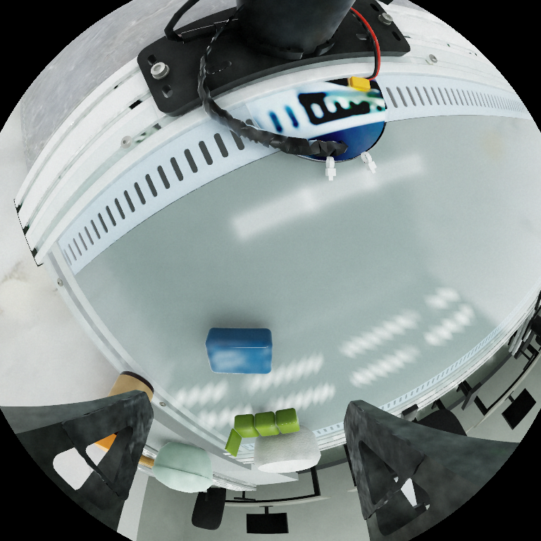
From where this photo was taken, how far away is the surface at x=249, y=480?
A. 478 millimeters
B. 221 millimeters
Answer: A
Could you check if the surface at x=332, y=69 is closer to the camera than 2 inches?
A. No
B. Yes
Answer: A
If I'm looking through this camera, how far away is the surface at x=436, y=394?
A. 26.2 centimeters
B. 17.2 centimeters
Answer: A
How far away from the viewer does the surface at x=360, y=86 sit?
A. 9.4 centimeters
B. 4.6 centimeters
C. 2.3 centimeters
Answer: A
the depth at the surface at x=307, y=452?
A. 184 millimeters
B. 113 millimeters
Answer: A
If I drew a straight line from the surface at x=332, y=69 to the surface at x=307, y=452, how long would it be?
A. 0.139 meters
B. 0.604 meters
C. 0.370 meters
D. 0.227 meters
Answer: C
